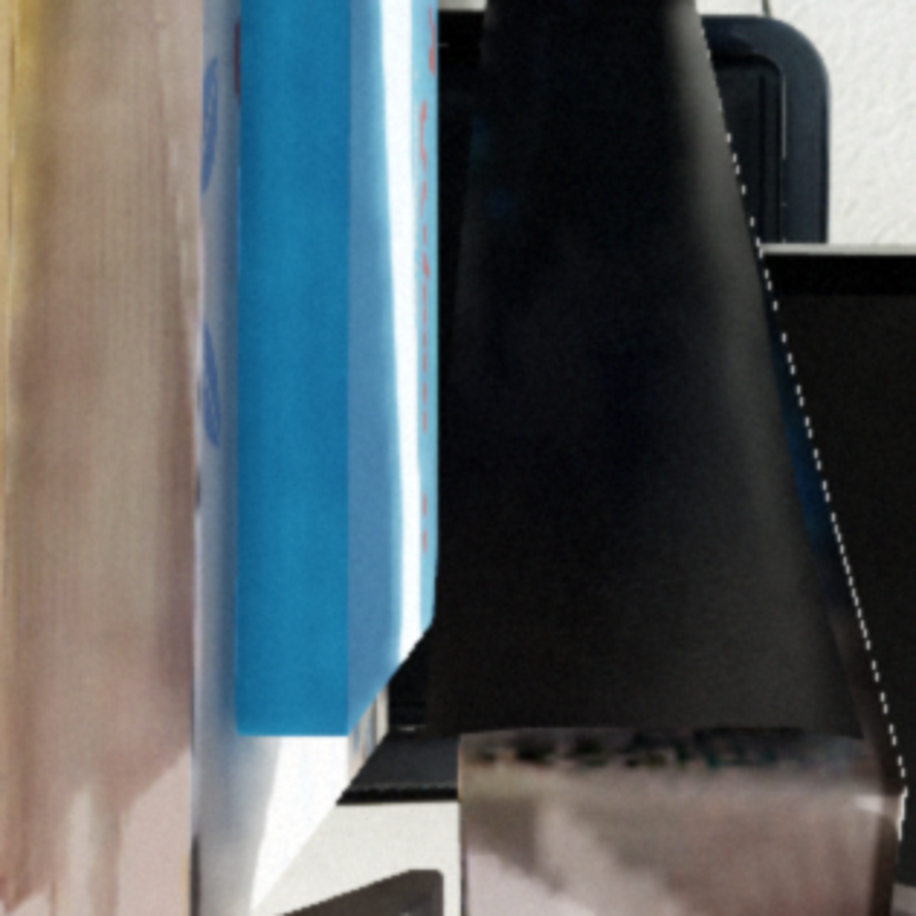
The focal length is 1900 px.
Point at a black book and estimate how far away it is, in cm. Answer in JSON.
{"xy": [688, 888], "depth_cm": 10.0}
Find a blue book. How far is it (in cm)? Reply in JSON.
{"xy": [343, 91], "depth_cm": 25.9}
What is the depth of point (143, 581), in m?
0.23
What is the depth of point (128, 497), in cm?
23.3
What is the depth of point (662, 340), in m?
0.14
